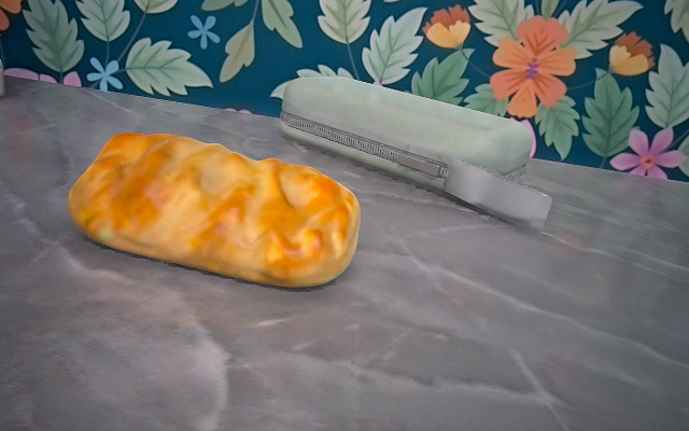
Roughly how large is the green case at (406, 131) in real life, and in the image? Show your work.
Actual span ≈ 16.8 cm
Edge pixels: (287, 86), (523, 175)
Span in pixels = √((523 - 287)² + (175 - 86)²) = 252 px
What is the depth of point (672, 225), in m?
0.32
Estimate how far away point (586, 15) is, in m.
0.43
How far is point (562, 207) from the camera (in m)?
0.32
